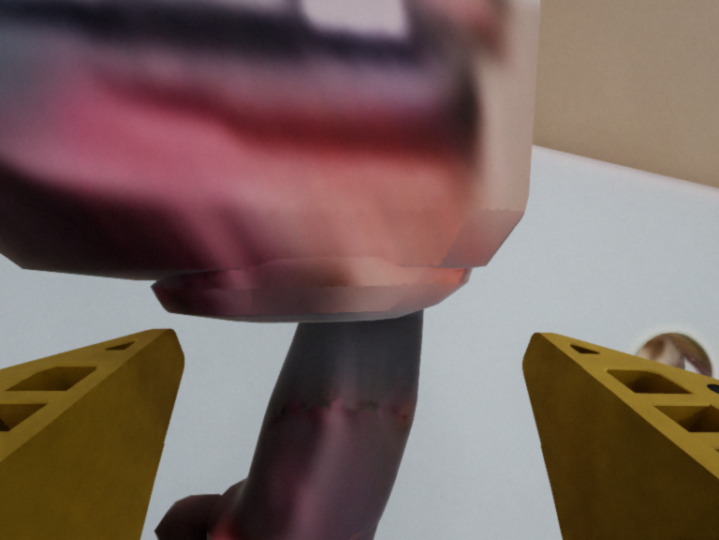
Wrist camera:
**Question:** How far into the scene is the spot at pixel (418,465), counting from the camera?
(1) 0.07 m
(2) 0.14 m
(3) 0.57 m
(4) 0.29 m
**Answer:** (2) 0.14 m

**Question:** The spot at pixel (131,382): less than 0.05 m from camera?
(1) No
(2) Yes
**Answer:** (1) No

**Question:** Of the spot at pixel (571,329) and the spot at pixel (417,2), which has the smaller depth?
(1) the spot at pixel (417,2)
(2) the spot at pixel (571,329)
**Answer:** (1) the spot at pixel (417,2)

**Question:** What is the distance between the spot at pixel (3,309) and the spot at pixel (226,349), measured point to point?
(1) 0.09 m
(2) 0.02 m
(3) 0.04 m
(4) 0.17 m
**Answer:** (1) 0.09 m

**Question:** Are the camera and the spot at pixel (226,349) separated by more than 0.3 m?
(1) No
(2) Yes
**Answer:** (1) No

